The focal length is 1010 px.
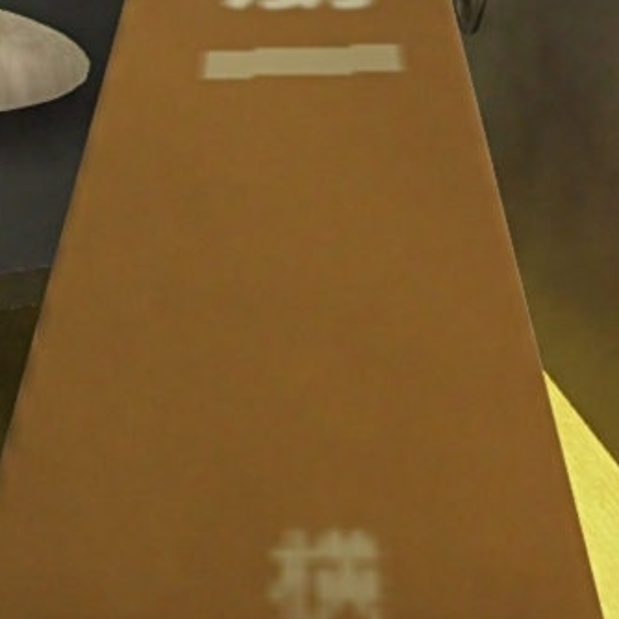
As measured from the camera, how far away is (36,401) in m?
0.077

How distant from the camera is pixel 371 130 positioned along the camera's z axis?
0.107 meters

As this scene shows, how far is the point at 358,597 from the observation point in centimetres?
6.4

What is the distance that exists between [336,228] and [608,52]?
0.169 m

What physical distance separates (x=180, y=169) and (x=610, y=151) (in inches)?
6.70

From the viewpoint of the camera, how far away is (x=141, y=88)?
113 millimetres

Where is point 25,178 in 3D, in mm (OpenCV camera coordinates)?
(-104, -47, 372)

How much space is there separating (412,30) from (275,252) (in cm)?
4.6

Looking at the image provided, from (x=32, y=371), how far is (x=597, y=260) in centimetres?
20.6

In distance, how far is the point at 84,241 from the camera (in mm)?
92

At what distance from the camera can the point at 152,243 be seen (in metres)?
0.092

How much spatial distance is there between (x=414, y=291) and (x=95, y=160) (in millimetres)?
36

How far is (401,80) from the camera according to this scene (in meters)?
0.115

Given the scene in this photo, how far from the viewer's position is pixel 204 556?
0.216 feet

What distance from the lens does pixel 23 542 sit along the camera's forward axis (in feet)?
0.218

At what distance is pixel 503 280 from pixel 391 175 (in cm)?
1.8

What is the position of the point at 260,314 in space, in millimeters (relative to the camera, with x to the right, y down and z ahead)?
(-4, 0, 85)

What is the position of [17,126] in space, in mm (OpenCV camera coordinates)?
(-114, -71, 399)
